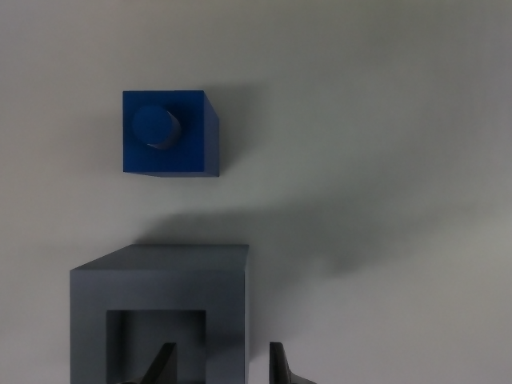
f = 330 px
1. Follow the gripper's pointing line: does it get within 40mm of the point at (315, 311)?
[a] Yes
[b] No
[b]
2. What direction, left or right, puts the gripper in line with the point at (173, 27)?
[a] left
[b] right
[a]
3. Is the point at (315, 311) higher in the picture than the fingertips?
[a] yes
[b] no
[a]
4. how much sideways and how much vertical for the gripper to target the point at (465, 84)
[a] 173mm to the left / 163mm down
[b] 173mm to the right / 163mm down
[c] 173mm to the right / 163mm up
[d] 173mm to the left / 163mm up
[c]
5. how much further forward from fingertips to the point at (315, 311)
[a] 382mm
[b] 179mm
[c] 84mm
[c]
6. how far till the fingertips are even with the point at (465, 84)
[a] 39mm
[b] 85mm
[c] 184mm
[b]
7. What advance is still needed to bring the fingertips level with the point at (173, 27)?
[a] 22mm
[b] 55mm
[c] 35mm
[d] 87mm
[d]
